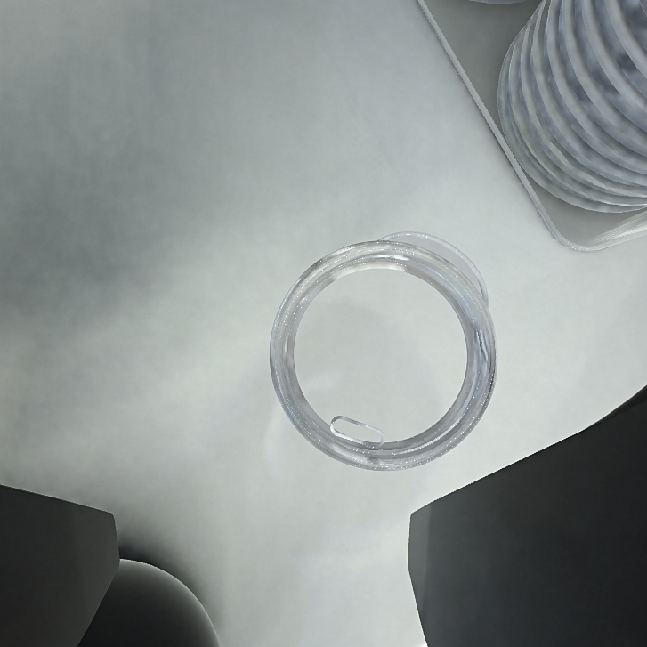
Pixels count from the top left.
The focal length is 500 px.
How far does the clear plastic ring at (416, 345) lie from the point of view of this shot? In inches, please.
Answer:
7.3 inches
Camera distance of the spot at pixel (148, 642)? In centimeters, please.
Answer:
12.5 centimeters
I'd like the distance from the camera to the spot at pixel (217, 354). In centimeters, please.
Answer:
19.3 centimeters
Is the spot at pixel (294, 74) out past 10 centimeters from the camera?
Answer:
yes
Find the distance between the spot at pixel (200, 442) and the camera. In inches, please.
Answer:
7.5 inches
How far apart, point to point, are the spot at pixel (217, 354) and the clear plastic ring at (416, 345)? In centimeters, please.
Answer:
7.5 centimeters
